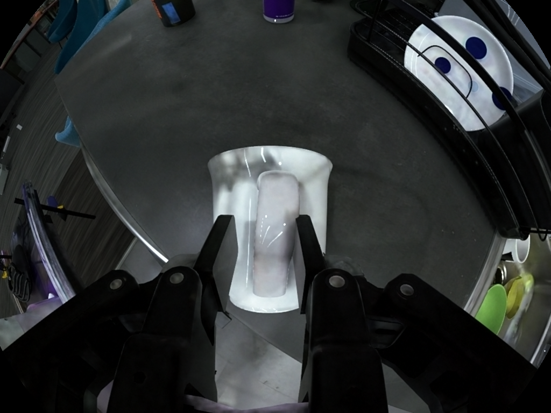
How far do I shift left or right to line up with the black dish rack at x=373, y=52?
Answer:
Right 11.9 cm.
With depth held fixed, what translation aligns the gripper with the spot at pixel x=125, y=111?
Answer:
Left 19.5 cm, up 7.5 cm.
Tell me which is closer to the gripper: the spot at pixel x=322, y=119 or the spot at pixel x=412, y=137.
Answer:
The spot at pixel x=322, y=119.
